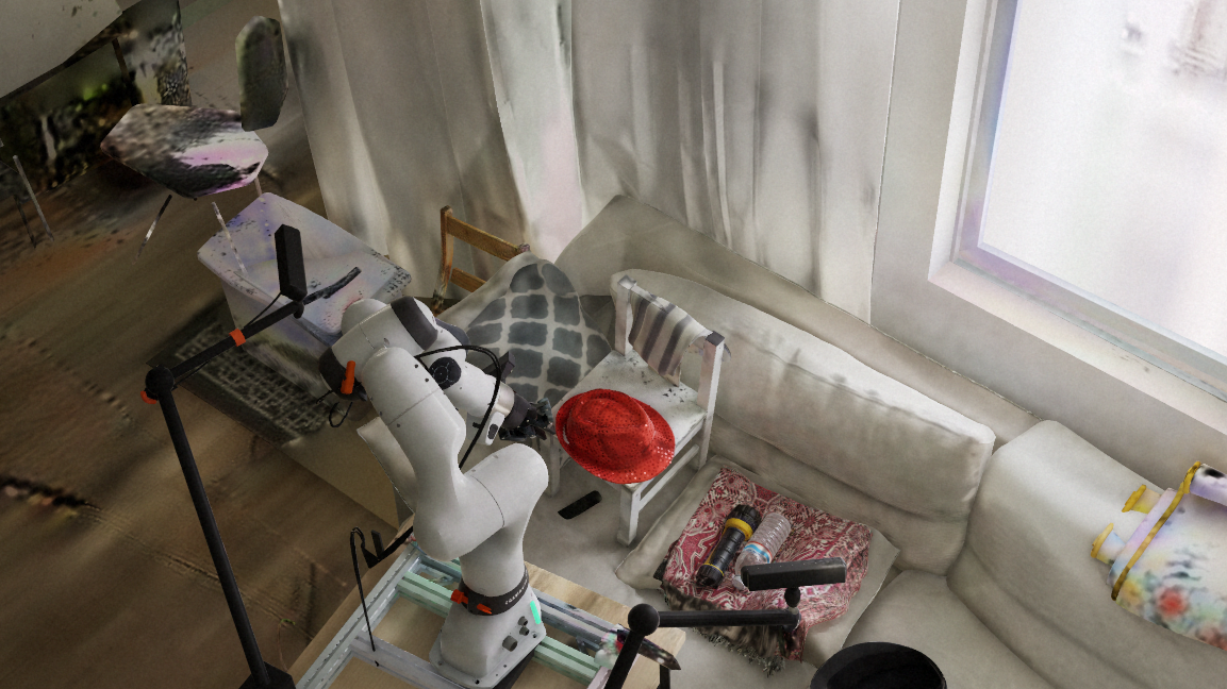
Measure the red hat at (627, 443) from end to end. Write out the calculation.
Actual size ≈ 26.8 cm
Opposite edges: (559, 409), (669, 464)
Apparent size = √((669 - 559)² + (464 - 409)²) = 123 px
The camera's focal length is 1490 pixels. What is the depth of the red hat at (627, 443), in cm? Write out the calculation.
Depth = focal length × actual size / apparent size = 1490 × 26.8 / 123 = 324.7 cm
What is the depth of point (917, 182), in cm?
304.5
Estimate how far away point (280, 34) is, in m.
4.147
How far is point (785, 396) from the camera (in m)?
3.197
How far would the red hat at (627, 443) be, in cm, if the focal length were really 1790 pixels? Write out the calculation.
Depth = focal length × actual size / apparent size = 1790 × 26.8 / 123 = 390.0 cm
